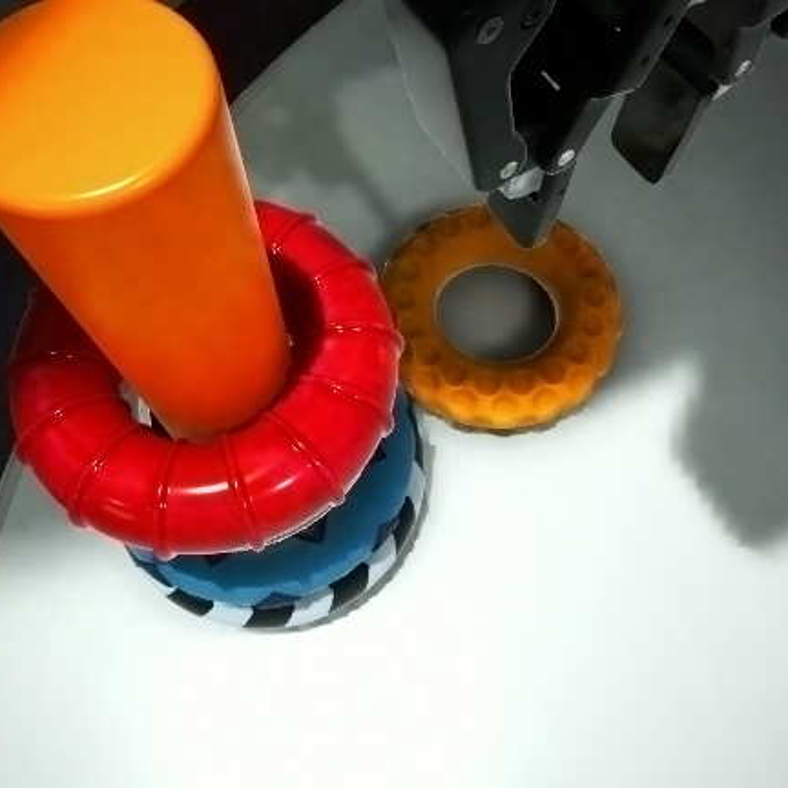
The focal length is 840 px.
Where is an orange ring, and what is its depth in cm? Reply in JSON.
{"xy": [531, 404], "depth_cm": 28.1}
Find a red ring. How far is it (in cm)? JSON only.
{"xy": [296, 476], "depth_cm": 18.1}
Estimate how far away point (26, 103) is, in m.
0.118
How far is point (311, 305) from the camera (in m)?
0.199
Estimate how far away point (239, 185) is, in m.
0.136
